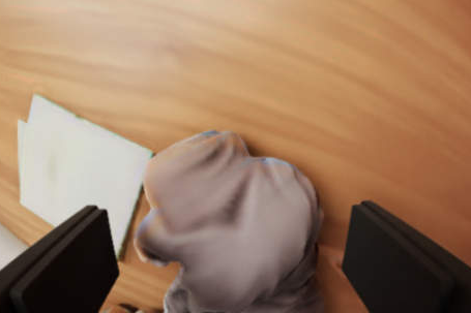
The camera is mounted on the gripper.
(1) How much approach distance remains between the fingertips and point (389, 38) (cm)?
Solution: 1.0 cm.
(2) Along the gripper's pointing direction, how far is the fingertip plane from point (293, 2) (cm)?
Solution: 1.4 cm.
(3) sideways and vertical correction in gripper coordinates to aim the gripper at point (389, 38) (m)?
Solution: 0.051 m to the right, 0.063 m up.
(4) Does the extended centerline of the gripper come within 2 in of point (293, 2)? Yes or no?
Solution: No.
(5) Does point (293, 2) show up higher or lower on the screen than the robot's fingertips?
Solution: Higher.
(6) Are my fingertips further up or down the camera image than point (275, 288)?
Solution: Up.
